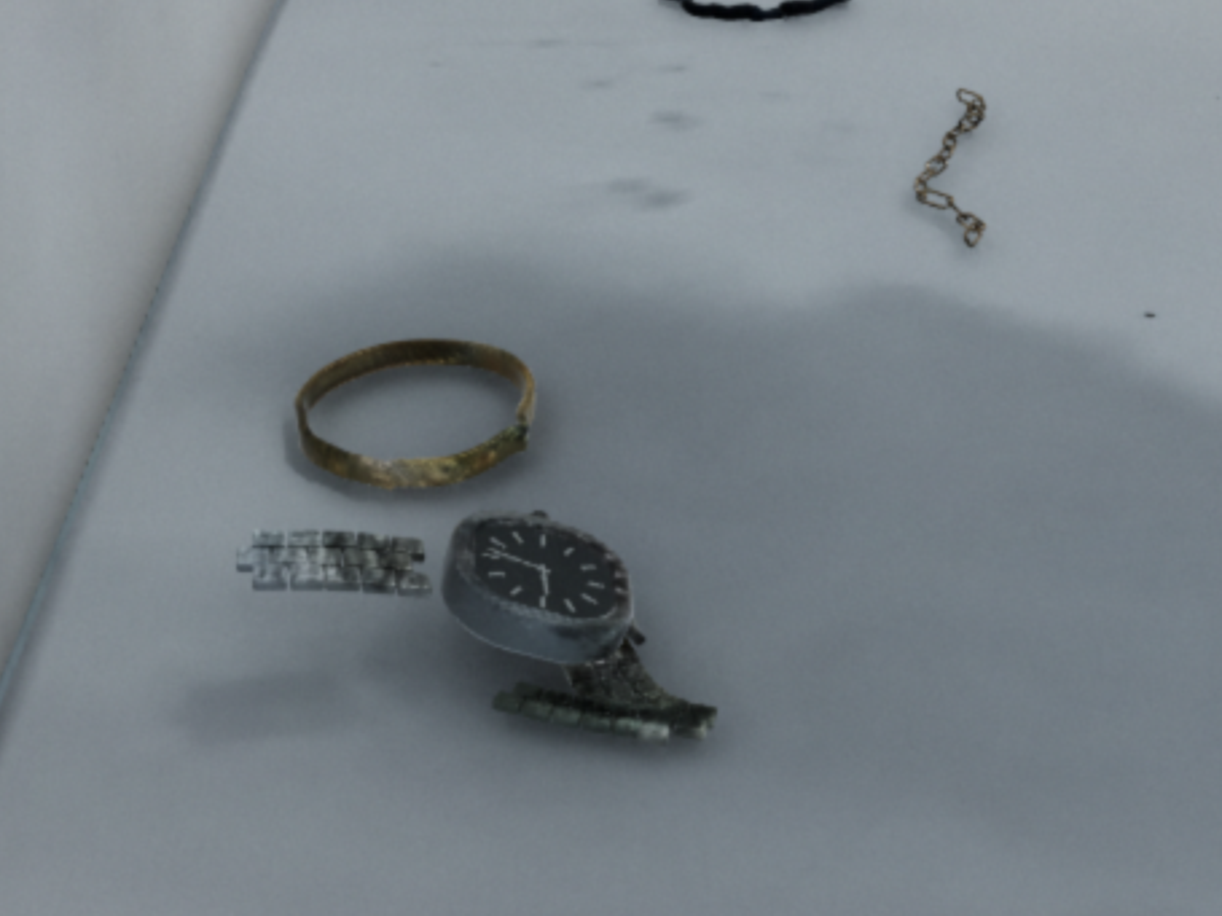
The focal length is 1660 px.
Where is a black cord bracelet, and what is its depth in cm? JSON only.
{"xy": [734, 12], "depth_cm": 66.3}
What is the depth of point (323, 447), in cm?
37.7
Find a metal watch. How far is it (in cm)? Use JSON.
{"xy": [522, 578], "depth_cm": 30.8}
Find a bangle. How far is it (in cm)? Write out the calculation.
Location: (433, 474)
Edge pixels: (296, 424), (534, 402)
Span in pixels = sqrt((534 - 296)^2 + (424 - 402)^2) = 239 px
Physical span: about 5.6 cm
Depth = focal length * physical span / span in pixels = 1660 * 5.6 / 239 = 38.9 cm
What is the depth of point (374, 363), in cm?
41.8
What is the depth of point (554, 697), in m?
0.30
